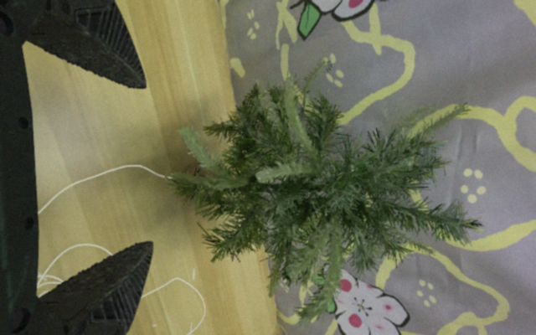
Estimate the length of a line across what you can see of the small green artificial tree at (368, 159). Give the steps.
Actual size ≈ 30.3 cm
Edge pixels: (208, 244), (464, 109)
Apparent size = √((464 - 208)² + (244 - 109)²) = 289 px
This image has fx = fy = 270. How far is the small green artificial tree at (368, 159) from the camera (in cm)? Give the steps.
Depth = focal length · actual size / apparent size = 270 · 30.3 / 289 = 28.3 cm
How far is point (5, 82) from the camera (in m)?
0.062
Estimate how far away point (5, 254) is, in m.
0.061
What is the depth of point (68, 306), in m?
0.106
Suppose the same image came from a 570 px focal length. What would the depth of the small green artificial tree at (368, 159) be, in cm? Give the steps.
Depth = focal length · actual size / apparent size = 570 · 30.3 / 289 = 59.8 cm
